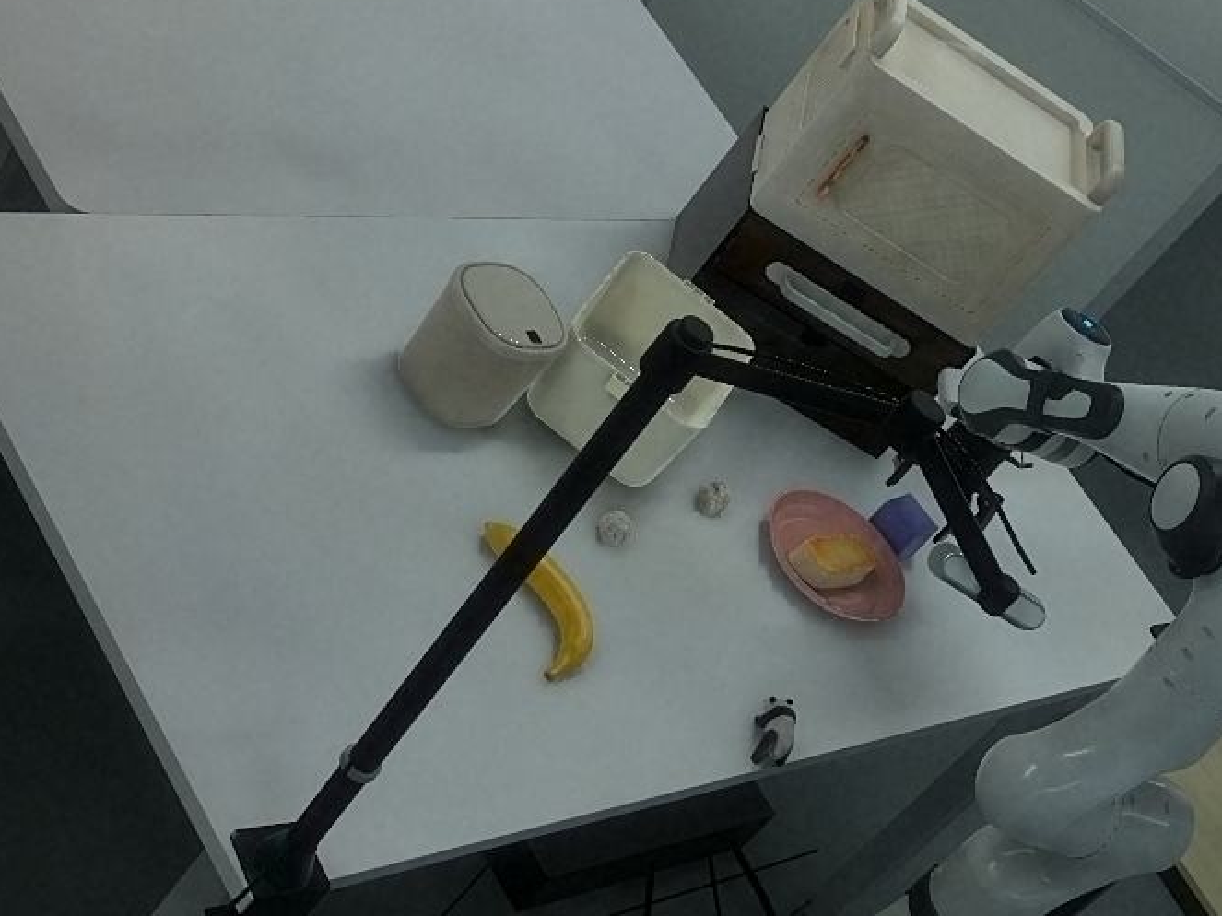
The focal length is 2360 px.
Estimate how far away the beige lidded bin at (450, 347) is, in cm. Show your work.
Actual span ≈ 18.7 cm
Edge pixels: (420, 404), (536, 281)
Span in pixels = √((536 - 420)² + (404 - 281)²) = 169 px
Depth = focal length · actual span / span in pixels = 2360 · 18.7 / 169 = 261.1 cm
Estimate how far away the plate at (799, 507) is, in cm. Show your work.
Actual span ≈ 19.6 cm
Edge pixels: (777, 497), (893, 614)
Span in pixels = √((893 - 777)² + (614 - 497)²) = 165 px
Depth = focal length · actual span / span in pixels = 2360 · 19.6 / 165 = 280.3 cm
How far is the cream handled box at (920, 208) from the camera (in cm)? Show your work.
Actual span ≈ 39.3 cm
Edge pixels: (788, 86), (1019, 299)
Span in pixels = √((1019 - 788)² + (299 - 86)²) = 314 px
Depth = focal length · actual span / span in pixels = 2360 · 39.3 / 314 = 295.4 cm
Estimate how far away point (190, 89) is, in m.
2.718
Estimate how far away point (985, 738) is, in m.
3.339
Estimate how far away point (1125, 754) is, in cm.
231.1
